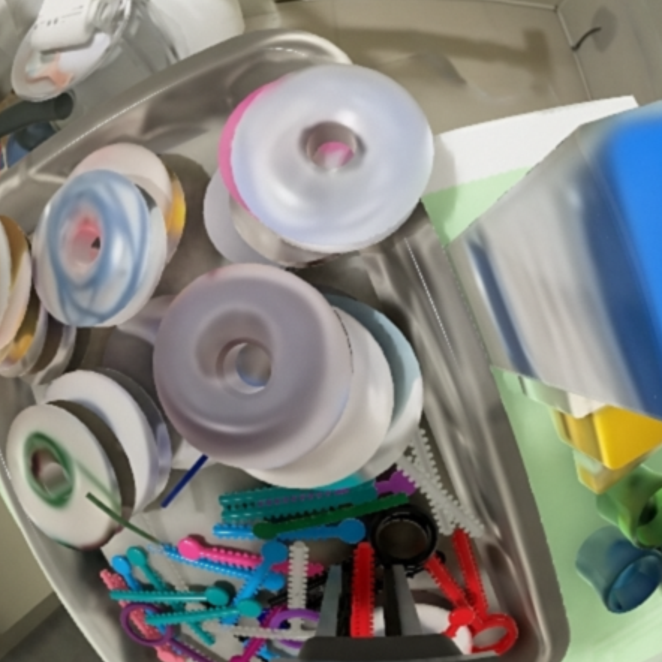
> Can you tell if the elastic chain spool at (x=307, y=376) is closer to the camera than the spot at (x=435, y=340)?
Yes
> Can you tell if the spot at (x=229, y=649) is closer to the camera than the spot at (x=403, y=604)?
No
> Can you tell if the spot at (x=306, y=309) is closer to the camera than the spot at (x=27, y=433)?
Yes
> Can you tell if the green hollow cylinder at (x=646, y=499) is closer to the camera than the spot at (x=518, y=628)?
Yes
